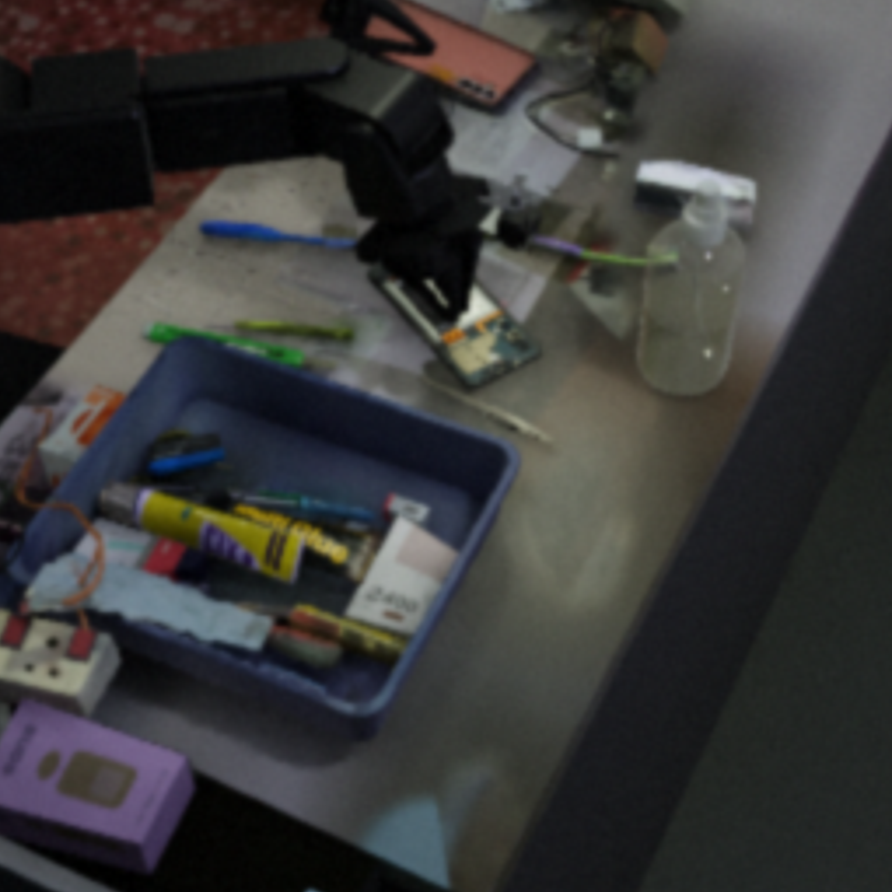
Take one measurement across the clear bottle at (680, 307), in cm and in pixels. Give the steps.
Actual span ≈ 7.0 cm
Edges: (644, 303), (737, 315)
Apparent span = √((737 − 644)² + (315 − 303)²) = 94 px
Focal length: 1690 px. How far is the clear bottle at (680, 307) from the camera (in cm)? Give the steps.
Depth = focal length × actual span ÷ apparent span = 1690 × 7.0 ÷ 94 = 125.9 cm
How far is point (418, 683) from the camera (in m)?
1.178
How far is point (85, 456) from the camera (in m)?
1.236
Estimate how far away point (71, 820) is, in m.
1.071
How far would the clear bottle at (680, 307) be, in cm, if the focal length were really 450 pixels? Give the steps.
Depth = focal length × actual span ÷ apparent span = 450 × 7.0 ÷ 94 = 33.5 cm
